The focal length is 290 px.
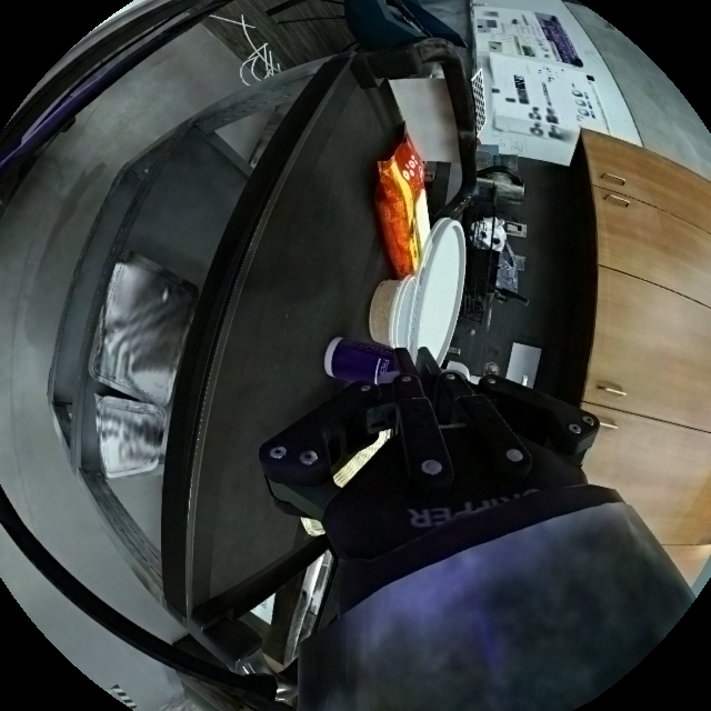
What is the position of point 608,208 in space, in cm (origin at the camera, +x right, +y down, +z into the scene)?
(91.5, -53.3, 66.0)

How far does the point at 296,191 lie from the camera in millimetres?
210

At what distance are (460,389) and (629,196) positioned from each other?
4.171 ft

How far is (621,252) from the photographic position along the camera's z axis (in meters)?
0.646

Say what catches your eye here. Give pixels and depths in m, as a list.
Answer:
- foil tray [158, 331]: 0.361 m
- round lid [440, 267]: 0.178 m
- service trolley [170, 228]: 0.397 m
- cabinet door [672, 383]: 0.543 m
- orange wet wipes packet [409, 206]: 0.330 m

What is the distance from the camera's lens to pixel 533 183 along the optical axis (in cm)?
102.9

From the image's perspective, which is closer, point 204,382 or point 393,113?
point 204,382

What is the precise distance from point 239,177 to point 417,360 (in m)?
0.574

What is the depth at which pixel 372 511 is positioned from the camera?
6.5 cm

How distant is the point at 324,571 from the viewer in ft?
1.919

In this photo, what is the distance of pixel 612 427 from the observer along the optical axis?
0.615 m

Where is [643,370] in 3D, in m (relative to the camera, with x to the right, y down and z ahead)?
(0.938, 0.049, 0.603)

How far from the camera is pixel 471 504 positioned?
0.064m

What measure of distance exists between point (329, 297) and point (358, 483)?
0.248 metres

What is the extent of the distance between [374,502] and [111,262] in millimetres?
471

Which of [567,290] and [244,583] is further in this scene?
[567,290]

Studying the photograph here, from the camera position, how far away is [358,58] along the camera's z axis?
202mm

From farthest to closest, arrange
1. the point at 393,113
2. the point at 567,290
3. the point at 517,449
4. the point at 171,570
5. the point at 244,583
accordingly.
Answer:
the point at 567,290 → the point at 393,113 → the point at 244,583 → the point at 171,570 → the point at 517,449
